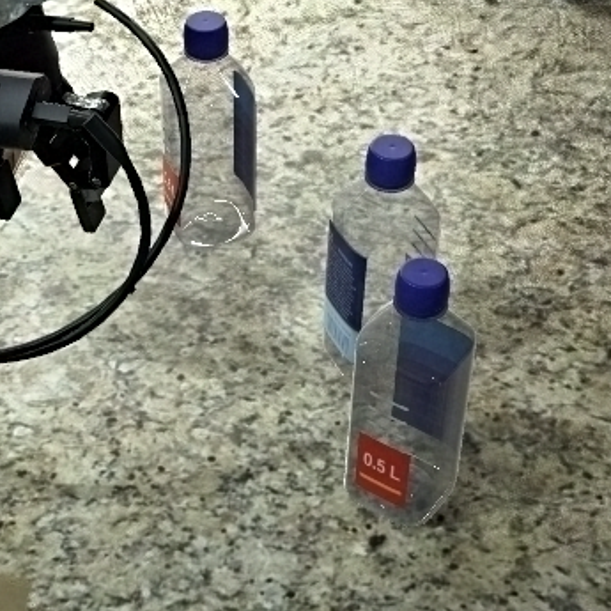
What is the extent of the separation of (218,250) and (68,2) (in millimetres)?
354

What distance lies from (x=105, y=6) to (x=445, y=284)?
251 millimetres

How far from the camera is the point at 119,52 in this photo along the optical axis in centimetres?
141.5

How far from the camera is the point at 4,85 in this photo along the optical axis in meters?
0.905

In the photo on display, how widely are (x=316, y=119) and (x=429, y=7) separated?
19.4cm

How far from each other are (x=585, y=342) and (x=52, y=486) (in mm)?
382

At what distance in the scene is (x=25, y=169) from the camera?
4.253ft

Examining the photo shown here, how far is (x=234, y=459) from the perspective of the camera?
109.2 centimetres

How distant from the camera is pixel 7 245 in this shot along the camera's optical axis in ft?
4.040

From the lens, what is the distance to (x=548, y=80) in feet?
4.620

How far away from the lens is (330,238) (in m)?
1.095

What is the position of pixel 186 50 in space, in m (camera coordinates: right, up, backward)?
(-0.081, 0.174, -1.141)

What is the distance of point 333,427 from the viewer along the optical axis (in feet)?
3.663

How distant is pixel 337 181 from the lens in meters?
1.301

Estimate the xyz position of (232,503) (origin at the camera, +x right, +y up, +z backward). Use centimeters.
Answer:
(-4.6, -12.4, -106.6)

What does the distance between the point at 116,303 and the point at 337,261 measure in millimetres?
203

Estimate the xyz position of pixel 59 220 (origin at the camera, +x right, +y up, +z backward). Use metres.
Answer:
(-0.184, 0.063, -1.254)
